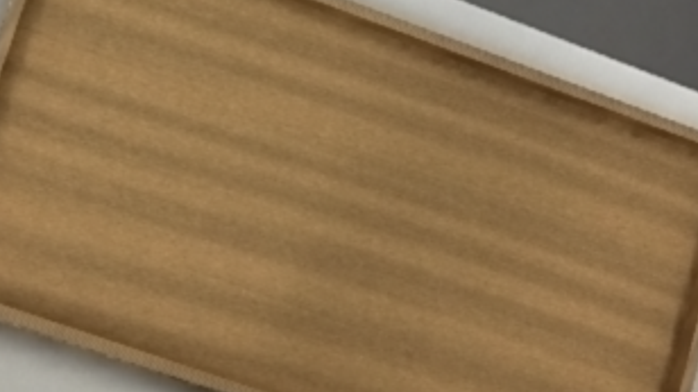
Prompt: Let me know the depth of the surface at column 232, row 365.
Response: 1.088 m

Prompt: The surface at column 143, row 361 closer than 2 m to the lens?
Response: Yes

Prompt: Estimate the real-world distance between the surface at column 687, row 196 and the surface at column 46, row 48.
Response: 0.434 m

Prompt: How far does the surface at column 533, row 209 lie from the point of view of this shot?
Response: 1.156 m

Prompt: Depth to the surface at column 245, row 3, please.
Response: 1.117 m

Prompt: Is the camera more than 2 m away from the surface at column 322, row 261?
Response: No

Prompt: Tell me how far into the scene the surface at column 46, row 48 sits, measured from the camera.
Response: 1.078 m

